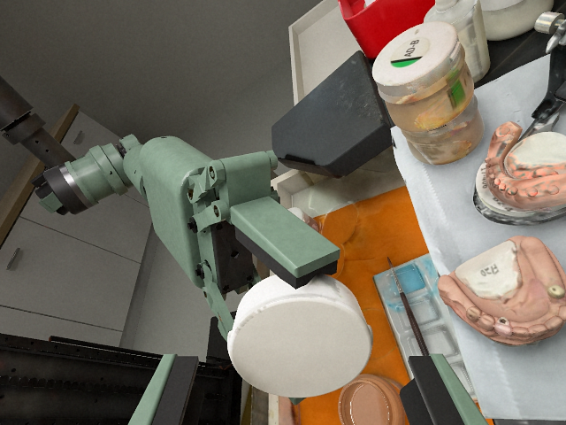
Q1. does the pink dental model @ x=510, y=281 exceed 10 cm in distance from the camera
True or false?
A1. true

Q2. quick q: the white lid @ x=332, y=323 farther from cam than the lidded jar @ x=425, y=117? True or false?
A2. false

Q3. Which of the two, point x=72, y=187 or point x=534, y=111, is further from the camera?
A3. point x=72, y=187

